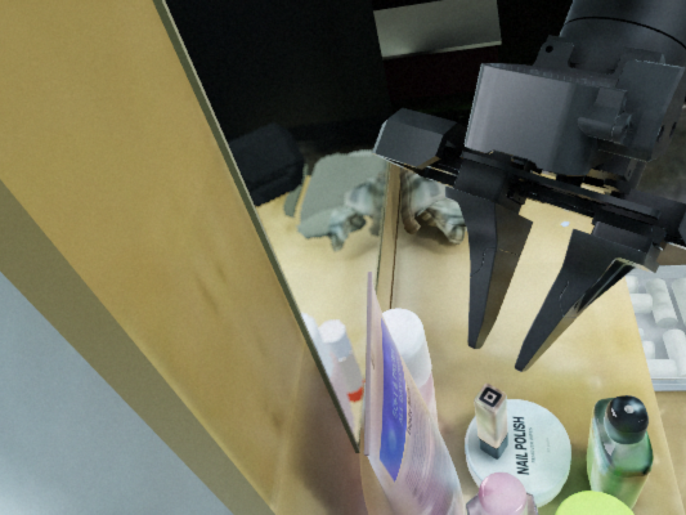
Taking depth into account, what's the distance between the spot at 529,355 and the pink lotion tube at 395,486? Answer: 3.7 inches.
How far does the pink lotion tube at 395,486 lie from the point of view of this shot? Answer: 8.5 inches.
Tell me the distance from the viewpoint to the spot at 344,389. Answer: 11.7 inches.
